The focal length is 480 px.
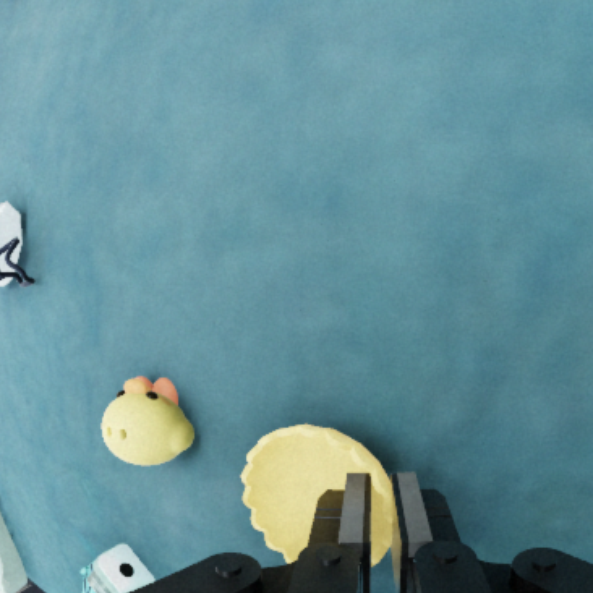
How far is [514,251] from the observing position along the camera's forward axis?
12.0 centimetres

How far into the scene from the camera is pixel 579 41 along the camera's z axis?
0.10 metres

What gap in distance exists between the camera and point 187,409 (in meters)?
0.18

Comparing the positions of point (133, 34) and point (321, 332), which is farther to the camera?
point (133, 34)

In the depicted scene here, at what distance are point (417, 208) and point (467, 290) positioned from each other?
0.091 feet

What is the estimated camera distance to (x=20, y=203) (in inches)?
9.51

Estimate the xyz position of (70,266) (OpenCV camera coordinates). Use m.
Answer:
(-0.110, -0.012, 0.217)

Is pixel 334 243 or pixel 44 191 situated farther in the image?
pixel 44 191

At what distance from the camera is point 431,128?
128mm

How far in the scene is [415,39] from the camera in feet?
0.42

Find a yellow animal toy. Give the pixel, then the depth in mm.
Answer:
(151, 417), 168 mm

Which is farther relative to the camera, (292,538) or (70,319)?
(70,319)

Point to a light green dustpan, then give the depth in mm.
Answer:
(0, 558), 287 mm

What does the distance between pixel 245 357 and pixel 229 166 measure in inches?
2.63

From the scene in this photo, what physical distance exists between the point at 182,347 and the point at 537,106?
14.8 cm

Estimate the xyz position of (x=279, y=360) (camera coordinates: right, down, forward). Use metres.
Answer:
(-0.006, 0.021, 0.161)

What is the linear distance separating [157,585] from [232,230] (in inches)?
4.62

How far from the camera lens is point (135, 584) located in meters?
0.21

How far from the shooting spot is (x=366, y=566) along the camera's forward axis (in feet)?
0.30
